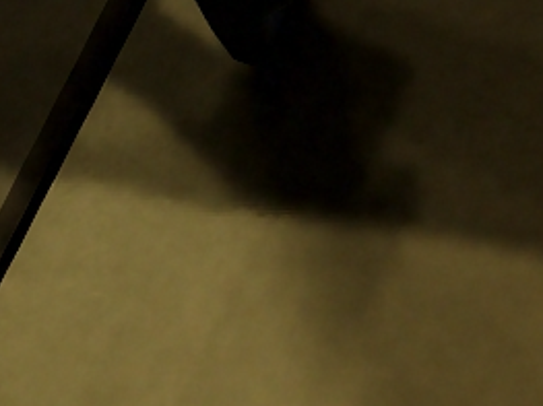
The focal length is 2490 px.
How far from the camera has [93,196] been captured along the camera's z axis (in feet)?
0.984

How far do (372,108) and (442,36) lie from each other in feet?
0.038

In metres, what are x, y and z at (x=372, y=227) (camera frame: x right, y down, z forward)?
(0.011, 0.003, 0.277)

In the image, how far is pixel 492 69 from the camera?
0.924ft

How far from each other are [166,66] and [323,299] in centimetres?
4.5

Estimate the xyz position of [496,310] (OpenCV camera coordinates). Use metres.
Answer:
(0.024, 0.011, 0.264)

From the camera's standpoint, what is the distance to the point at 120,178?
0.299 metres

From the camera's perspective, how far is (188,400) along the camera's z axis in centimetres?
27.6

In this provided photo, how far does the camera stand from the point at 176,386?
27.8 cm

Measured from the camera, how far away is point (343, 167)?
0.932 ft

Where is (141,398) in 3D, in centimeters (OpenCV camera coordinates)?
(-1.5, 2.2, 27.9)

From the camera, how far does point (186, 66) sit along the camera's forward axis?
30.4 cm

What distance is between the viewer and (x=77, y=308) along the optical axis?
29.1 centimetres

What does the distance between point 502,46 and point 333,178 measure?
2.4cm

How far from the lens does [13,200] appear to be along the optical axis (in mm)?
309
